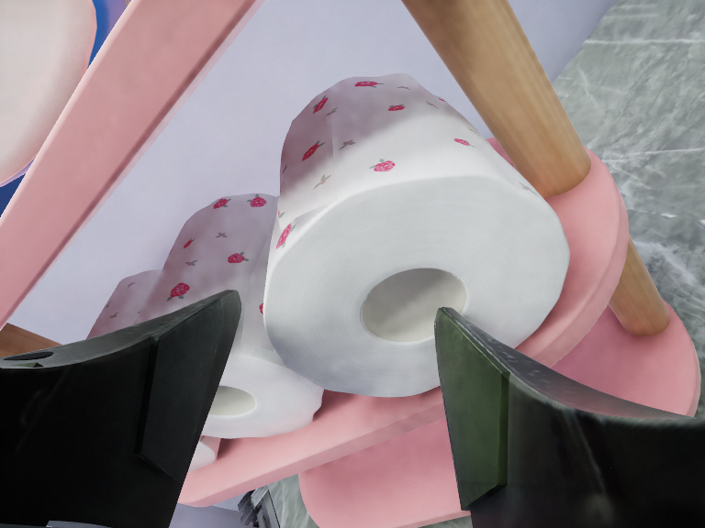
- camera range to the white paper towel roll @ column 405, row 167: 10.9 cm
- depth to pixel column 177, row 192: 40.6 cm
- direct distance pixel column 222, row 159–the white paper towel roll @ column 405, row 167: 35.2 cm
